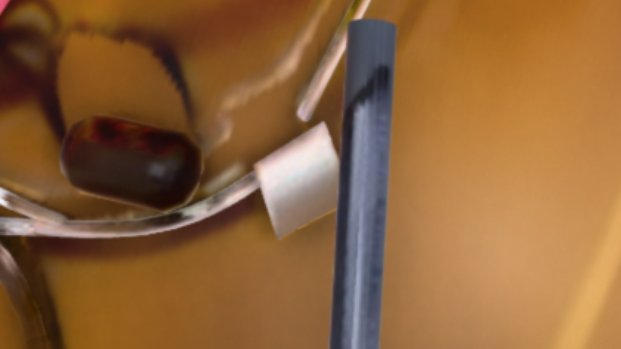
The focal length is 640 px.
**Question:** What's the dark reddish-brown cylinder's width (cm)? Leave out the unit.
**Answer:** 2.1

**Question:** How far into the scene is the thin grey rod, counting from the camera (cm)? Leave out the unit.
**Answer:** 8.6

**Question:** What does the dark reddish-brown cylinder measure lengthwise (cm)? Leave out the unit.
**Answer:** 3.3

